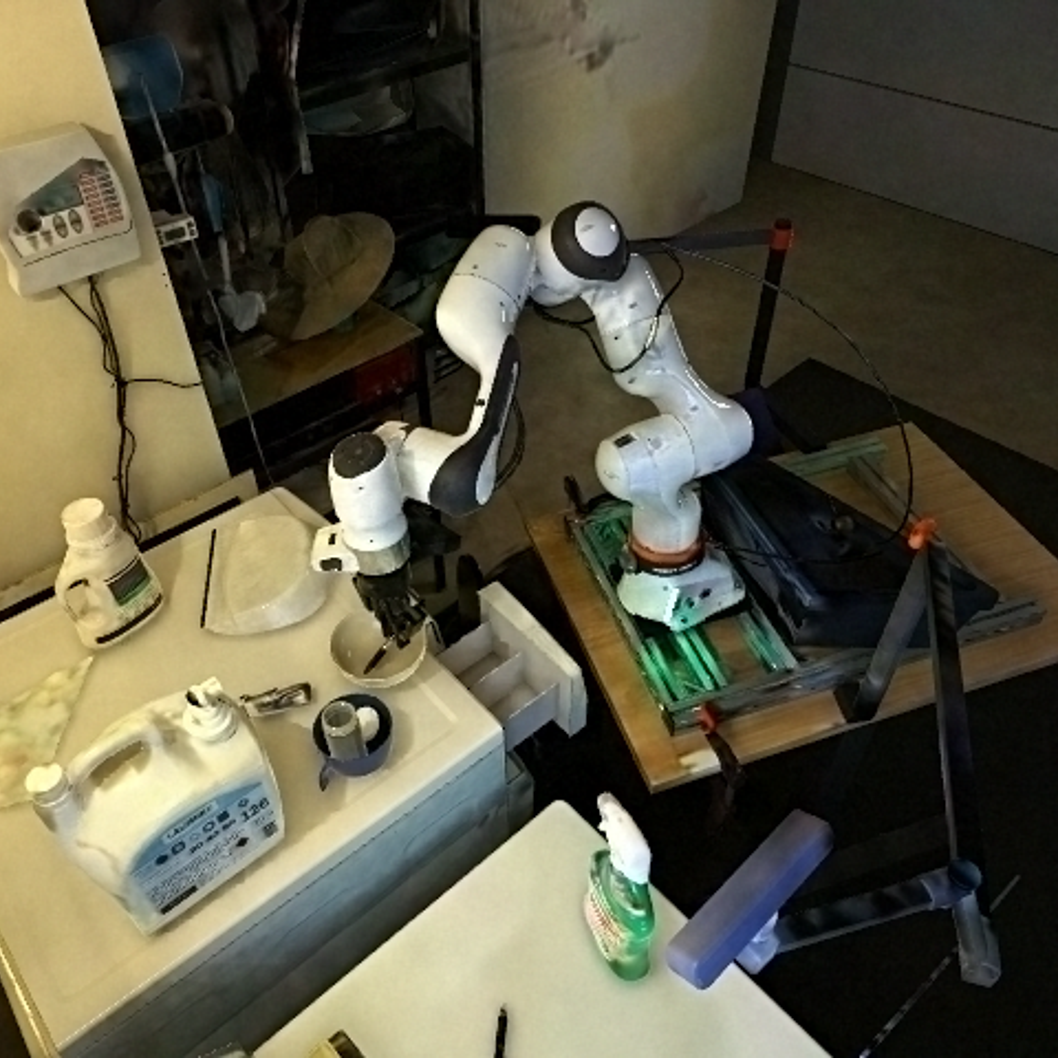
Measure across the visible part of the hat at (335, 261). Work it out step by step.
Real size ≈ 37.6 cm
Opposite edges: (271, 334), (377, 216)
Size in pixels = √((377 - 271)² + (334 - 216)²) = 159 px
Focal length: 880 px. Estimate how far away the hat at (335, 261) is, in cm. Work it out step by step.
Distance = focal length · real size / size in pixels = 880 · 37.6 / 159 = 208.1 cm
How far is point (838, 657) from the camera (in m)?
1.478
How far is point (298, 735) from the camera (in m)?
1.242
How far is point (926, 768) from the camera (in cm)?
231.6
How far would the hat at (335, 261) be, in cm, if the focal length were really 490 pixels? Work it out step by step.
Distance = focal length · real size / size in pixels = 490 · 37.6 / 159 = 115.9 cm
